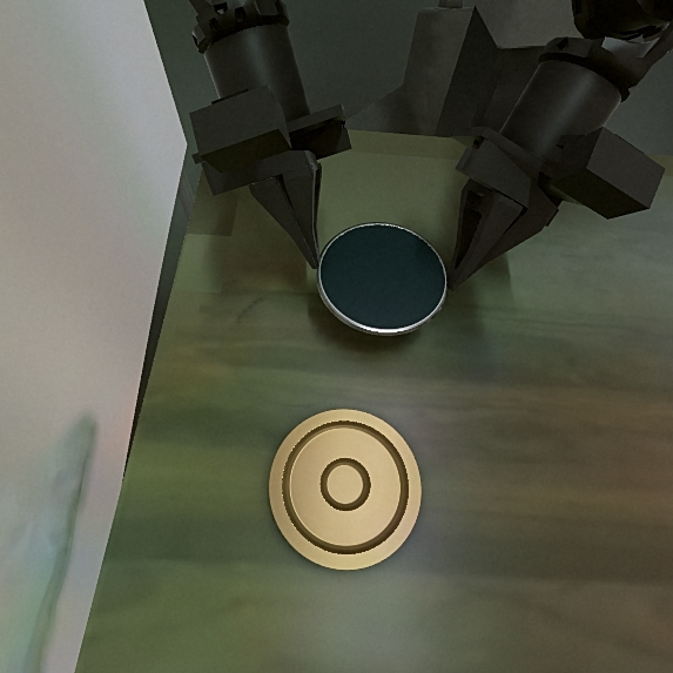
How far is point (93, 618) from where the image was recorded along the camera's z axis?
265 millimetres

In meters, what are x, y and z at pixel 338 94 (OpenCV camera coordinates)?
(0.009, -0.946, 1.649)

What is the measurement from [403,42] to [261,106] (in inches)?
79.52

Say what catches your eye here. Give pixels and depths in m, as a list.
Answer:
- dark teal coaster (395, 295): 0.328 m
- round gold lid (340, 466): 0.314 m

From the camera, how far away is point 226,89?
0.266 meters

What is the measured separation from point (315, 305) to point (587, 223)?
0.301 m

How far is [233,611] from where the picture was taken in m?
0.272

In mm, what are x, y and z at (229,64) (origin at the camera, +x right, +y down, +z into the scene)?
(-65, -166, 256)

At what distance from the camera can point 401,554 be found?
0.293 m

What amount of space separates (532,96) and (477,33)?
1.325 ft

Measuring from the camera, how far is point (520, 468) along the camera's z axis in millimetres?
325

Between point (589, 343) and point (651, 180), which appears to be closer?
point (651, 180)

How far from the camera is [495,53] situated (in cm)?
54.0

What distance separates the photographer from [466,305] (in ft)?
1.269

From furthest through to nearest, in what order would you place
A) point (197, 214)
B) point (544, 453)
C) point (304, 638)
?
point (197, 214)
point (544, 453)
point (304, 638)

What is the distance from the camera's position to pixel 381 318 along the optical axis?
31.8cm

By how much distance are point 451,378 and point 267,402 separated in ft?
0.508

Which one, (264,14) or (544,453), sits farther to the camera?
(544,453)
